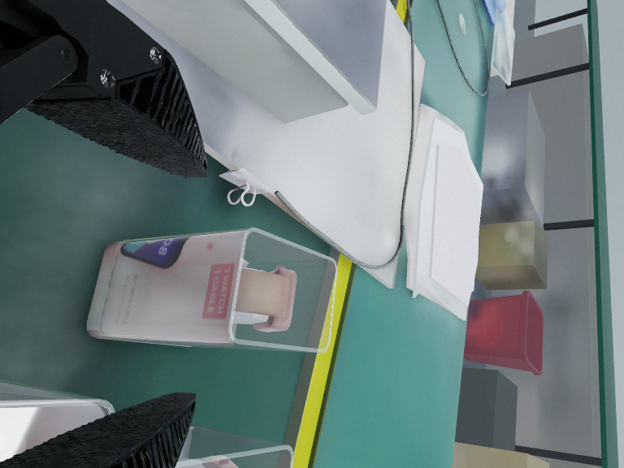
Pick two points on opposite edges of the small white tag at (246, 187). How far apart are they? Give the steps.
Real span ≈ 3.1 cm
Edge pixels: (240, 168), (252, 203)
Span in pixels = √((252 - 240)² + (203 - 168)²) = 37 px
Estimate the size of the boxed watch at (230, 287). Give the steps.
Real span ≈ 15.7 cm
Edge pixels: (96, 281), (335, 292)
Span in pixels = √((335 - 96)² + (292 - 281)²) = 239 px
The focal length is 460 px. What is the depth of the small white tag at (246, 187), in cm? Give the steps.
Depth = focal length × real span / span in pixels = 460 × 3.1 / 37 = 38.5 cm
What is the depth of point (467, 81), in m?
0.94
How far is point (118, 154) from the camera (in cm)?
32.6
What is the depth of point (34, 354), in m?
0.27
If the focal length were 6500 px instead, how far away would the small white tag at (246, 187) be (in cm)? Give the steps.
Depth = focal length × real span / span in pixels = 6500 × 3.1 / 37 = 544.6 cm
